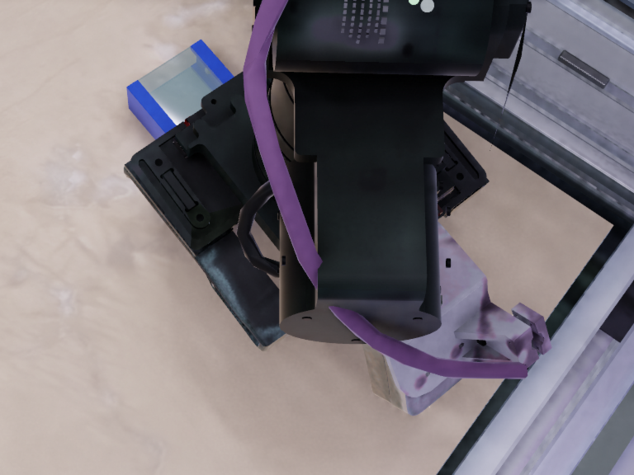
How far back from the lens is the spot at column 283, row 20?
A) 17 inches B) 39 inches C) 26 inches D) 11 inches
A)
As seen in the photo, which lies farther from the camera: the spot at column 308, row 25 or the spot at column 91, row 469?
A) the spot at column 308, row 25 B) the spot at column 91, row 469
B)
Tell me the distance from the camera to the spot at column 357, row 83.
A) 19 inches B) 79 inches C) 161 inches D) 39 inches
A)
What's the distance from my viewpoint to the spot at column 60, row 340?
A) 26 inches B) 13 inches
A)
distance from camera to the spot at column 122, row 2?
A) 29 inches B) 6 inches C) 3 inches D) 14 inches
A)
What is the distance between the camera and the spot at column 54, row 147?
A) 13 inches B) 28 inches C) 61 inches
B)
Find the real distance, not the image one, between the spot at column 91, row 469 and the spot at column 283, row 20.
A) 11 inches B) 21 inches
A)
